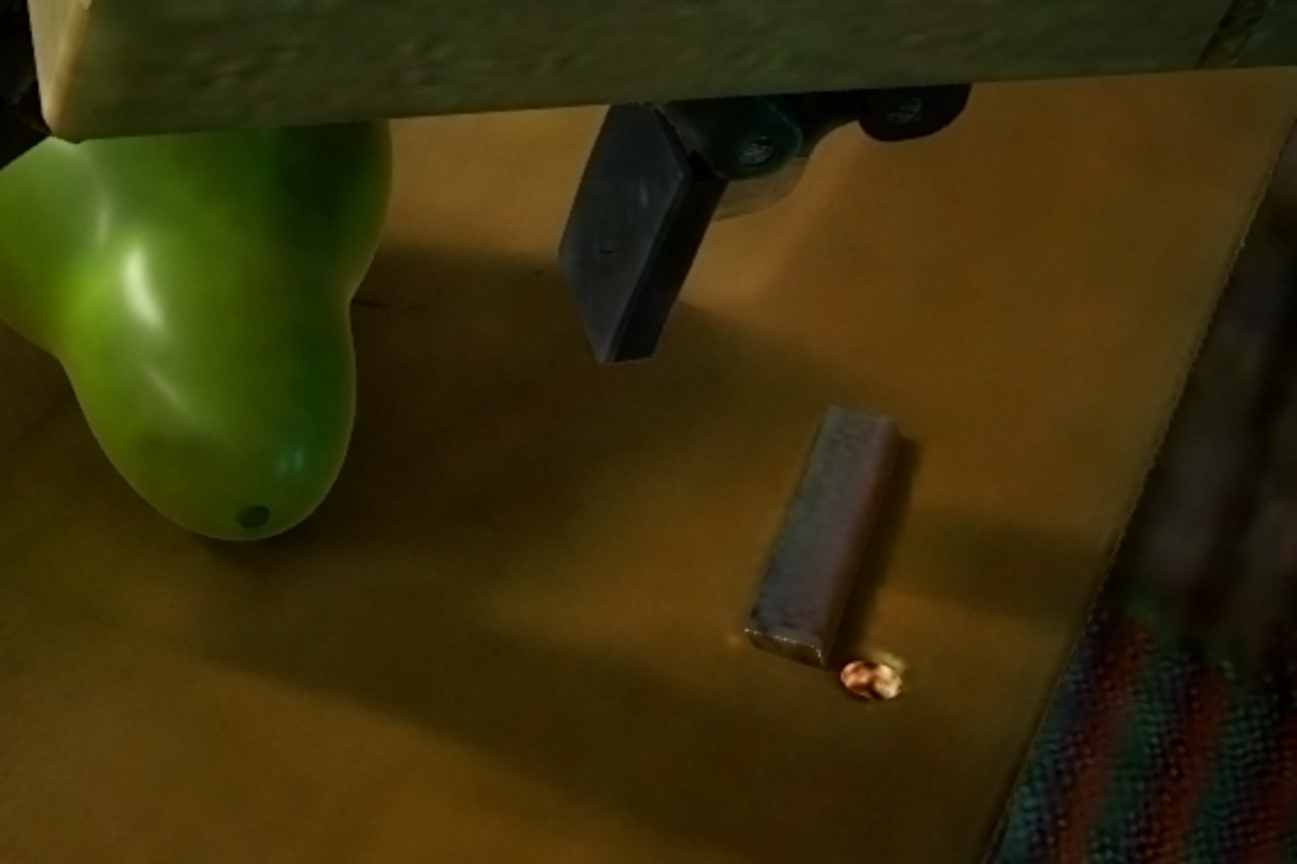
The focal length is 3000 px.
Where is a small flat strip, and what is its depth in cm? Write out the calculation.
Pixel: (821, 568)
Endpoints: (786, 520), (865, 547)
Size in pixels = sqrt((865 - 786)^2 + (547 - 520)^2) = 83 px
Real size ≈ 1.2 cm
Distance = focal length * real size / size in pixels = 3000 * 1.2 / 83 = 43.4 cm
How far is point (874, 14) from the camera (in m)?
0.21
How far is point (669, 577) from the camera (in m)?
0.41
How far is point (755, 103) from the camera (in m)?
0.35
